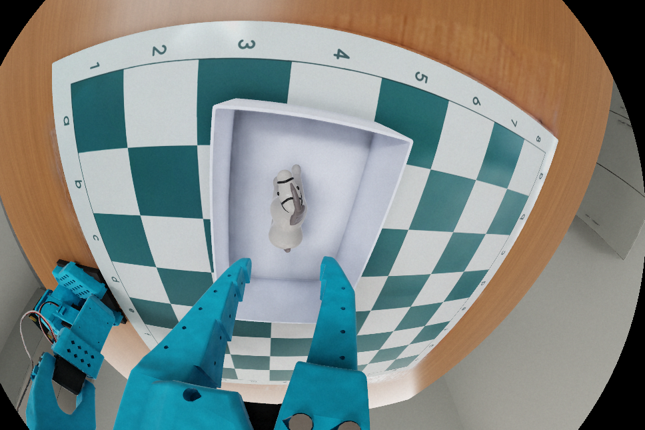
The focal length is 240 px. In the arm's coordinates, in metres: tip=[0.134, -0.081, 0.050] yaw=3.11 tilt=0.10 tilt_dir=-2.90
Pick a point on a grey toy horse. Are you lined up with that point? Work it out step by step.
Grey toy horse: at (288, 236)
Going straight down, the gripper lands at: (283, 230)
Offset right in the picture ≈ 0.002 m
Offset up in the picture ≈ -0.003 m
Picture right, in the arm's axes = (cos(yaw), sin(yaw)) = (cos(3.11), sin(3.11)) = (-1.000, 0.032)
Picture up, in the arm's axes = (-sin(yaw), cos(yaw)) = (-0.032, -1.000)
Move = offset right × picture right + offset up × picture up = 0.002 × (-1.000, 0.032) + (-0.003) × (-0.032, -1.000) = (-0.002, 0.003) m
Goal = tip + move = (0.134, -0.081) + (-0.002, 0.003) = (0.132, -0.078) m
Length of the move = √((-0.002)² + 0.003²) = 0.004 m
Lined up (within 0.02 m)? 0.004 < 0.02, so yes
